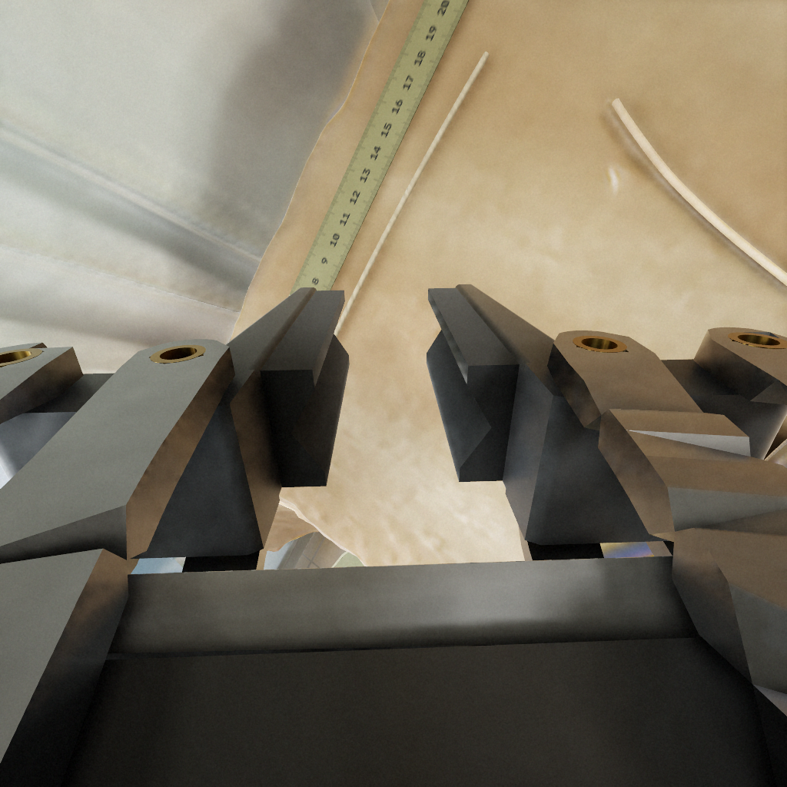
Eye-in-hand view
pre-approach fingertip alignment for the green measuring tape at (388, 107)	Right: 0 cm, then up: 7 cm.
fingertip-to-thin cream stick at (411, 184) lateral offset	Right: 1 cm.
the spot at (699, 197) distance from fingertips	11 cm.
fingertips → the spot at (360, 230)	8 cm.
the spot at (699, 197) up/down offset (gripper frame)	Up: 3 cm.
